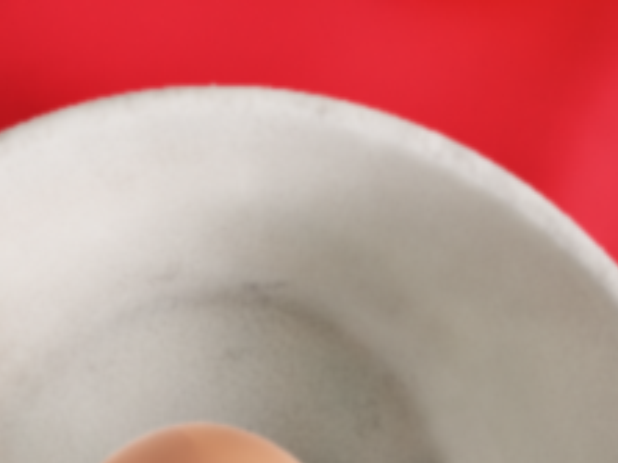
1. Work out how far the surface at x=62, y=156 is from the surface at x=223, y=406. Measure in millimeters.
That's roughly 59 mm.
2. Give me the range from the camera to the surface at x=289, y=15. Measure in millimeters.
About 165 mm from the camera.
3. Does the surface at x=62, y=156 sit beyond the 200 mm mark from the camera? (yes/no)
no
